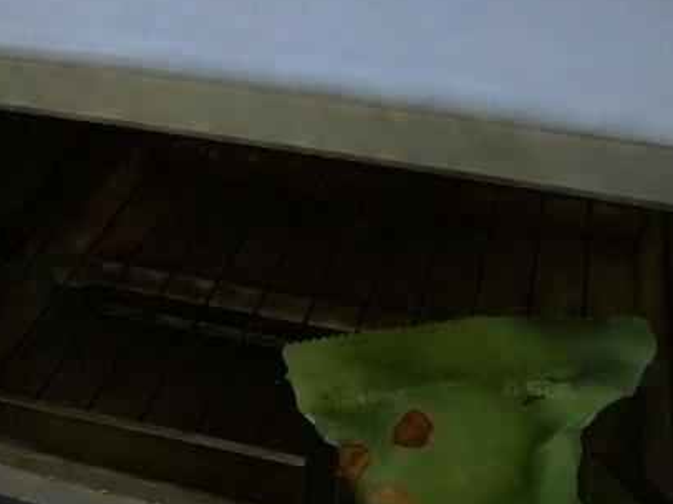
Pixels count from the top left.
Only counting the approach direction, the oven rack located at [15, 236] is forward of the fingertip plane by 14 cm.
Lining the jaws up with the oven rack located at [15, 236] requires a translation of 16 cm left and 4 cm up.
